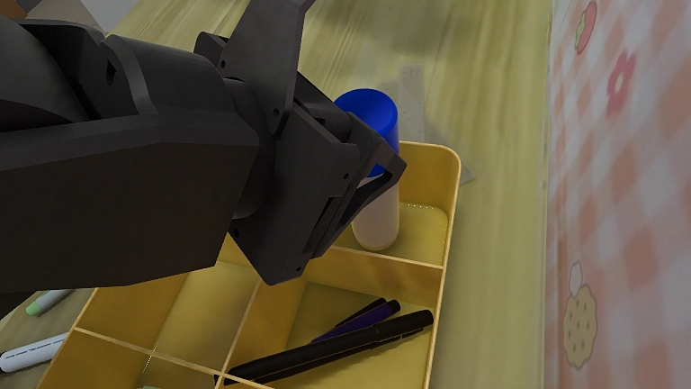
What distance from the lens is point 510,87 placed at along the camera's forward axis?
0.394 meters

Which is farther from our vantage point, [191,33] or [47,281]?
[191,33]

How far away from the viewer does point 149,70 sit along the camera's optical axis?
109mm

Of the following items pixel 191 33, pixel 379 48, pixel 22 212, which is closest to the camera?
pixel 22 212

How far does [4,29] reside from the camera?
105mm

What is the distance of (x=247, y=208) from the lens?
149 millimetres

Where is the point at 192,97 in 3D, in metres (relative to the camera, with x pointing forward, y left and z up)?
(0.114, 0.045, 0.029)

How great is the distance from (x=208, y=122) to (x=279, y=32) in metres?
0.046

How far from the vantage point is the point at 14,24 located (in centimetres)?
11.4

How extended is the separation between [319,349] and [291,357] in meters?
0.017

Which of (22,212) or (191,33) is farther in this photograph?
(191,33)

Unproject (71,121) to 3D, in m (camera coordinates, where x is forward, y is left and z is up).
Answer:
(0.088, 0.062, 0.017)

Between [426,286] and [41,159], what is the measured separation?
0.711 feet

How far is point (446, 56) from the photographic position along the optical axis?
0.435m

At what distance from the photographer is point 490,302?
285 millimetres

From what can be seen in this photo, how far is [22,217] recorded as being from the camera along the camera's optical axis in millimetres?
85

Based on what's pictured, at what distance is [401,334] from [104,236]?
7.80 inches

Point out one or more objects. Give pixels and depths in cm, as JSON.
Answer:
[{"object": "black pen", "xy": [294, 355], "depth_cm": 22.5}, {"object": "green capped white marker", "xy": [49, 296], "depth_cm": 33.5}, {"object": "clear ruler", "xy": [406, 74], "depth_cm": 42.6}]
